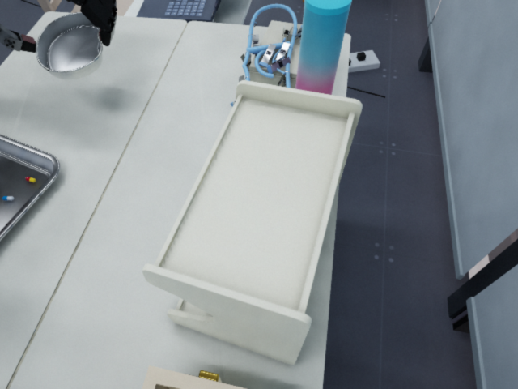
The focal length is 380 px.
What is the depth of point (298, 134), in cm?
50.9
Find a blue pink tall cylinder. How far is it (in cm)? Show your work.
Pixel: (329, 35)
Edges: (300, 45), (340, 51)
Size in the image = √((340 - 300)² + (51 - 45)²) = 40 px
True size ≈ 6.6 cm
Depth = focal length × true size / size in the image = 380 × 6.6 / 40 = 62.7 cm
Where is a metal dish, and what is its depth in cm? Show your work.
Pixel: (67, 58)
Edges: (35, 51), (100, 42)
Size in the image = √((100 - 35)² + (51 - 42)²) = 66 px
True size ≈ 11.4 cm
Depth = focal length × true size / size in the image = 380 × 11.4 / 66 = 65.6 cm
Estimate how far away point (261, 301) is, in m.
0.355
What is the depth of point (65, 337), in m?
0.531
